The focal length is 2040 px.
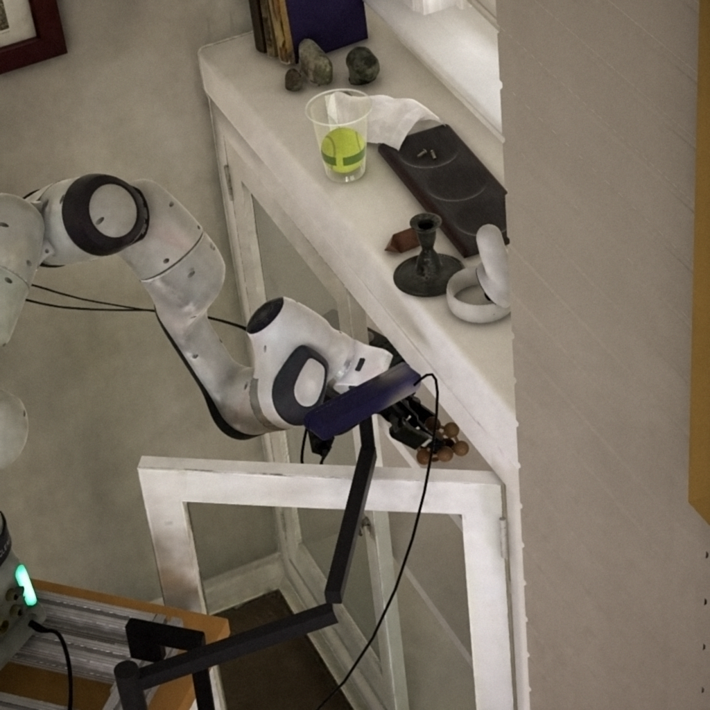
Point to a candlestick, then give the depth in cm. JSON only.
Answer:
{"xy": [423, 274], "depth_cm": 270.9}

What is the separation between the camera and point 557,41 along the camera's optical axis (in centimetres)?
198.9

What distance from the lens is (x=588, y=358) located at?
218.1cm

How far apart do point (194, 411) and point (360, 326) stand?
0.74 metres

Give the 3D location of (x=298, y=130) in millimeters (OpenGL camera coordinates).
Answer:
(-84, 335, -3043)

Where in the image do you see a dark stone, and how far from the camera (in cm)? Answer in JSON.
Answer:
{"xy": [360, 56], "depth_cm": 310.3}

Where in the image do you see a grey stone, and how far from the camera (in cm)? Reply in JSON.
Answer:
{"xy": [313, 68], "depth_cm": 311.9}

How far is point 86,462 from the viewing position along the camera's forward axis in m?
3.64

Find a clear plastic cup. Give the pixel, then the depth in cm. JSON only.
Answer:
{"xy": [340, 106], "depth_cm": 291.9}

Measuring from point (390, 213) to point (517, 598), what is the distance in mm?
566

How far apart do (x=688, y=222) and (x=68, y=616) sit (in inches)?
46.94

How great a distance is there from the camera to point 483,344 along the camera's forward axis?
8.547 feet

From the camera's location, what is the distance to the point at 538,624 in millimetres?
2628

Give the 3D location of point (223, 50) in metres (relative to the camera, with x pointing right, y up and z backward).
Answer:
(-0.209, 0.485, -3.248)

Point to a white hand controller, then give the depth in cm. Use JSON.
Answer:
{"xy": [499, 291], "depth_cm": 261.4}

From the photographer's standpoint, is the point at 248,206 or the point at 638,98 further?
the point at 248,206

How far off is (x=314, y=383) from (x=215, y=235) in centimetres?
74.9

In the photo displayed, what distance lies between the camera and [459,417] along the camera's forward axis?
268.9 cm

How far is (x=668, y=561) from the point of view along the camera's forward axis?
2.17 meters

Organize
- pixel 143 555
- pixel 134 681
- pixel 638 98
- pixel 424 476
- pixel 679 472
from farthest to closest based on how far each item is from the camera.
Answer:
1. pixel 143 555
2. pixel 424 476
3. pixel 134 681
4. pixel 679 472
5. pixel 638 98

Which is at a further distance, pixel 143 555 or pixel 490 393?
pixel 143 555

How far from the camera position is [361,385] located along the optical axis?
2.59 meters
